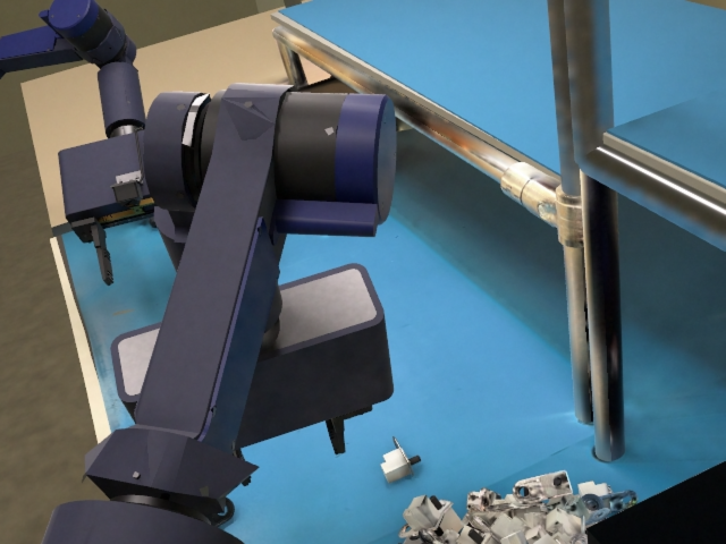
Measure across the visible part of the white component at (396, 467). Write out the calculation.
Actual size: about 2.9 cm
Edge pixels: (389, 483), (404, 452)
Apparent size = sqrt((404 - 389)^2 + (483 - 452)^2) = 34 px
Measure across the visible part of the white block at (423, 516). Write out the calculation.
Actual size: about 2.9 cm
Edge pixels: (403, 516), (443, 516)
Apparent size = 443 - 403 = 40 px
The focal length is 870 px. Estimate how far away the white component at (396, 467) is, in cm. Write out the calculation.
Distance = focal length * actual size / apparent size = 870 * 2.9 / 34 = 74.2 cm
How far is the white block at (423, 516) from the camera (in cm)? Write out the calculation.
Distance = focal length * actual size / apparent size = 870 * 2.9 / 40 = 63.1 cm
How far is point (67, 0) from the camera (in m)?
0.961
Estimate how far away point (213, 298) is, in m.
0.310
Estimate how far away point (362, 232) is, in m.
0.341
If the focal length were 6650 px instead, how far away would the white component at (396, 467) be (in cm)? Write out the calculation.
Distance = focal length * actual size / apparent size = 6650 * 2.9 / 34 = 567.2 cm
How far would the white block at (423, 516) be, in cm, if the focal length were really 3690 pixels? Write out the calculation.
Distance = focal length * actual size / apparent size = 3690 * 2.9 / 40 = 267.5 cm
